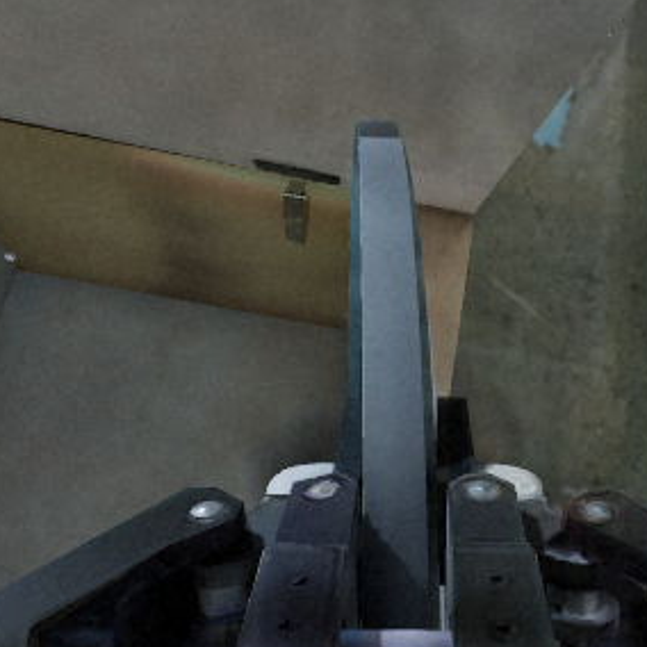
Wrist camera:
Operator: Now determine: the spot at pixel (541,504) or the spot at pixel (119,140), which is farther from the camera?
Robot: spot at pixel (119,140)
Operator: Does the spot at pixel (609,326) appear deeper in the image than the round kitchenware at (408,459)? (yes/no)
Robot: Yes
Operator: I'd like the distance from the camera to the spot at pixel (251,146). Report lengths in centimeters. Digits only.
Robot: 53.5
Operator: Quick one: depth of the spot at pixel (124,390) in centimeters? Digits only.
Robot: 83.5
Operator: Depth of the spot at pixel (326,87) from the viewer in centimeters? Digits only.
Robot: 37.4
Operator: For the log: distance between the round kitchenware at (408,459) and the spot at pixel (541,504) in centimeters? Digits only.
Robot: 2.4
